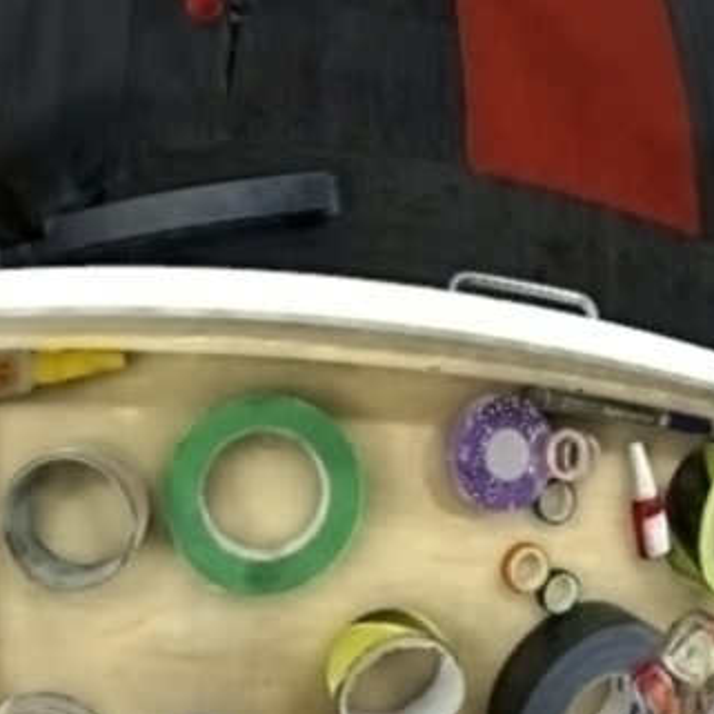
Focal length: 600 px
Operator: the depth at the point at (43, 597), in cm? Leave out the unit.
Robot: 32.6
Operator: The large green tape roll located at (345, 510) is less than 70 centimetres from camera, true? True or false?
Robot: true
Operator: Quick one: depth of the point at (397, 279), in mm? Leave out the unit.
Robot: 1152
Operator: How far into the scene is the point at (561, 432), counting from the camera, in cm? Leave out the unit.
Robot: 37.8
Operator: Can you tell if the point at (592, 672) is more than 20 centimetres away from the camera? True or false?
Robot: true
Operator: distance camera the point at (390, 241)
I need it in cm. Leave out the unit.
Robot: 115.5
